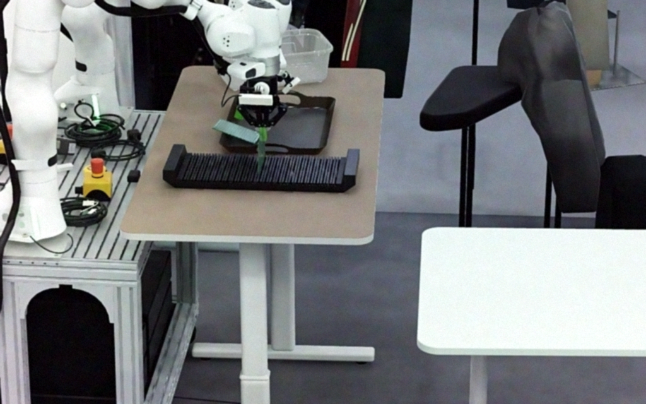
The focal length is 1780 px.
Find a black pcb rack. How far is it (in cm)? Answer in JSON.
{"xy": [207, 168], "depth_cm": 449.2}
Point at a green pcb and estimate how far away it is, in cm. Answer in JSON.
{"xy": [227, 125], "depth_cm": 475.0}
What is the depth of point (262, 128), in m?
4.465
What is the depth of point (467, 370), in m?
5.414
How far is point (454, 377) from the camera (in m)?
5.371
